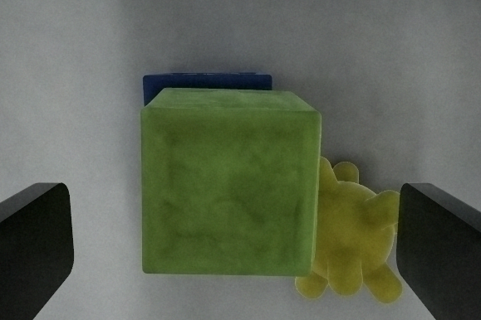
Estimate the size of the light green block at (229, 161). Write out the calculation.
Real size ≈ 6.3 cm
Endpoints: (228, 275), (231, 89)
Size in pixels = sqrt((231 - 228)^2 + (275 - 89)^2) = 186 px
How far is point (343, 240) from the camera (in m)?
0.191
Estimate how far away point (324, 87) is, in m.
0.234
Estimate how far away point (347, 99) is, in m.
0.236
